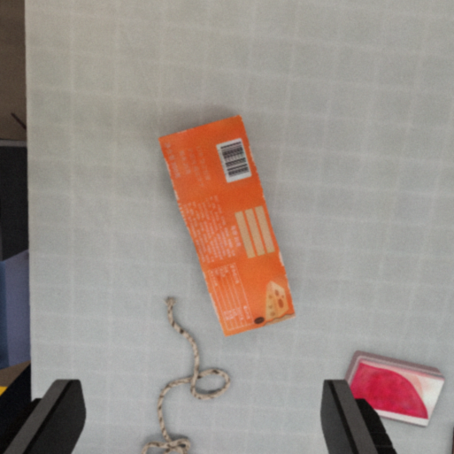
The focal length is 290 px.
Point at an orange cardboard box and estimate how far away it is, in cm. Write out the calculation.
Location: (237, 287)
Endpoints: (199, 125), (258, 328)
Apparent span = √((258 - 199)² + (328 - 125)²) = 211 px
Real span ≈ 22.5 cm
Distance = focal length · real span / apparent span = 290 · 22.5 / 211 = 30.9 cm
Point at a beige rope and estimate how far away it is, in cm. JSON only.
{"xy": [177, 449], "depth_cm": 39.8}
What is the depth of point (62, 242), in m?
0.357
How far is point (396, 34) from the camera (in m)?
0.324
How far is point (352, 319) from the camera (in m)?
0.384
